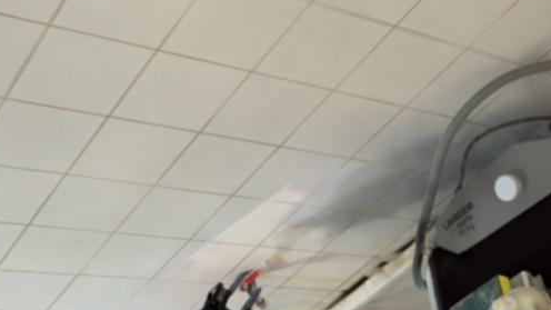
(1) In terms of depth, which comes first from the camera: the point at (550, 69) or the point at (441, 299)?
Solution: the point at (550, 69)
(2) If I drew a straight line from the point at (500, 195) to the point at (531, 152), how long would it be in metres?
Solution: They're about 0.1m apart.
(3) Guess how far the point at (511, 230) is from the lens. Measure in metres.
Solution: The camera is 1.5m from the point at (511, 230).
